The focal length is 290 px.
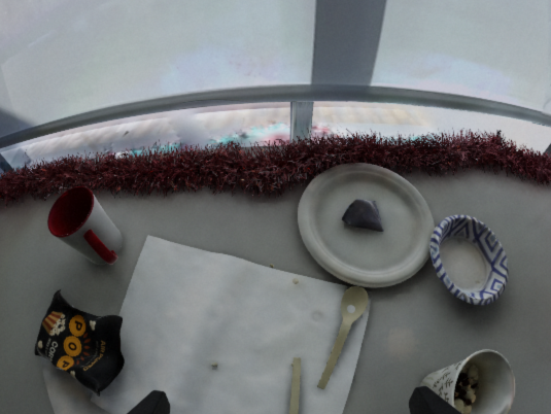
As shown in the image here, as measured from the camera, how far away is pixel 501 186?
48.4 centimetres

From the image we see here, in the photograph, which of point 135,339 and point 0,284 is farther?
point 0,284

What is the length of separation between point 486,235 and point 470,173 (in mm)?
173

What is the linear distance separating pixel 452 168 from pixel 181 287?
529mm

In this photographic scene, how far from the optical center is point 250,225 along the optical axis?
0.448m

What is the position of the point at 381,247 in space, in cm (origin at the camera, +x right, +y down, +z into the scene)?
(16.1, 6.1, 41.7)

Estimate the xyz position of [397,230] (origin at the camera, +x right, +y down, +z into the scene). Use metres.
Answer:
(0.194, 0.036, 0.433)

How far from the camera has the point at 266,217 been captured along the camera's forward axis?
0.455m

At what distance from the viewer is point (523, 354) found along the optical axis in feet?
0.977

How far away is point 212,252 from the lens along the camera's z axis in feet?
1.366

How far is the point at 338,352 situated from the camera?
32.9 centimetres

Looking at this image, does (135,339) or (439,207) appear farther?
(439,207)

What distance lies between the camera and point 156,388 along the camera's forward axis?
11.64 inches

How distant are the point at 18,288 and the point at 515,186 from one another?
3.425 feet

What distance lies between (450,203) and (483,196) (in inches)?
3.71

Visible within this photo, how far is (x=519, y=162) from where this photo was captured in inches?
19.40

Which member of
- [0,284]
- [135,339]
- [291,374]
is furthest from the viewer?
[0,284]

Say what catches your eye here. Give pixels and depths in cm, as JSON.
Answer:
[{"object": "white plate", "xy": [415, 221], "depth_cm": 43.8}, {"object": "blue patterned paper bowl", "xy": [475, 251], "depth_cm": 40.4}, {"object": "red tinsel garland", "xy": [87, 174], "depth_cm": 48.9}, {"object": "black packet", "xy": [83, 348], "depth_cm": 29.8}, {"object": "mug", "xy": [72, 211], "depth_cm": 38.2}]
